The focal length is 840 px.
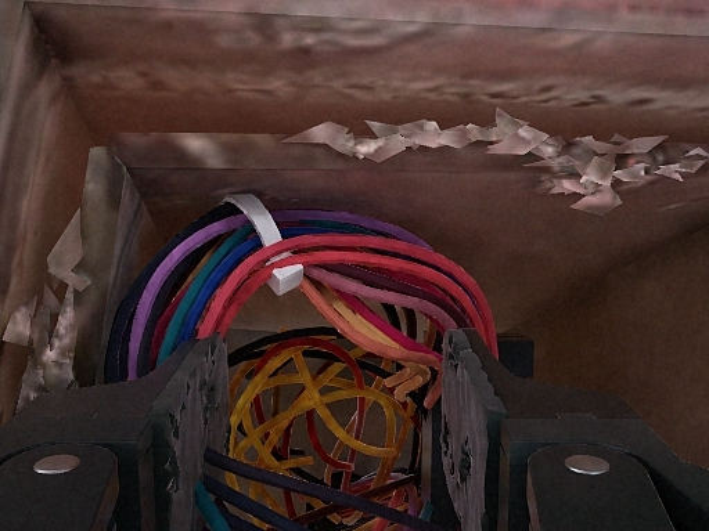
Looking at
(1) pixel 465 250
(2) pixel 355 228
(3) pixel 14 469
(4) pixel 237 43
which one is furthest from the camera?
(1) pixel 465 250

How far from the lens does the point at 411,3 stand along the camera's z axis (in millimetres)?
107

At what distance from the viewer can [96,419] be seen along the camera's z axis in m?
0.085

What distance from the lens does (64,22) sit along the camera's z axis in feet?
0.350

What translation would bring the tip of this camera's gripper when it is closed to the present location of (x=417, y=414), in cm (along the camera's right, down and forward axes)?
(1.7, 1.3, 5.6)

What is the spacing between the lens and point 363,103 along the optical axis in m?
0.132

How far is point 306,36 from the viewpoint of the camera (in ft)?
0.364

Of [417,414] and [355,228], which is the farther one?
[417,414]

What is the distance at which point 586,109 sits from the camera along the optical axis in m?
0.136

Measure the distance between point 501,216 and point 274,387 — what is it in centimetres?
7.1

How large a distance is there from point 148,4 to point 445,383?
0.214 feet

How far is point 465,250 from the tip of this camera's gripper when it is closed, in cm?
4.8

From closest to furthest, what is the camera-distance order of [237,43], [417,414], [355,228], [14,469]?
[14,469] → [237,43] → [355,228] → [417,414]

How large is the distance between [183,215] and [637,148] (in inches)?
2.75

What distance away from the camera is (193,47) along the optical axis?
0.114 meters

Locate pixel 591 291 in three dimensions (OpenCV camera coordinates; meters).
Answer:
(0.055, 0.006, 0.194)

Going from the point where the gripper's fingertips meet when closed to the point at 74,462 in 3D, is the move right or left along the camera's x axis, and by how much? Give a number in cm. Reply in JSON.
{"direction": "left", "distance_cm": 2.2}

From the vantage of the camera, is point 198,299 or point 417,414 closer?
point 198,299

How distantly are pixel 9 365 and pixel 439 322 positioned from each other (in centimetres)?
6.5

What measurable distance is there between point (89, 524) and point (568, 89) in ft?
0.313

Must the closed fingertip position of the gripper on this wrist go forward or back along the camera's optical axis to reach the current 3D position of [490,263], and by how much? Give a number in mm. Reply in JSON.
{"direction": "forward", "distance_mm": 45}

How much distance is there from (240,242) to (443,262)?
0.032 m

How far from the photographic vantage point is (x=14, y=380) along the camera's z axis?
0.377 ft

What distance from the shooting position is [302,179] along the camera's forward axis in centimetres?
11.9

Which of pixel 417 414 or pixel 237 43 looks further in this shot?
pixel 417 414

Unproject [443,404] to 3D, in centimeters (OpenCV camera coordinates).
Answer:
(1.3, 2.1, 12.5)

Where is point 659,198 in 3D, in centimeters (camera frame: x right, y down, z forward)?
(4.8, -1.0, 13.2)
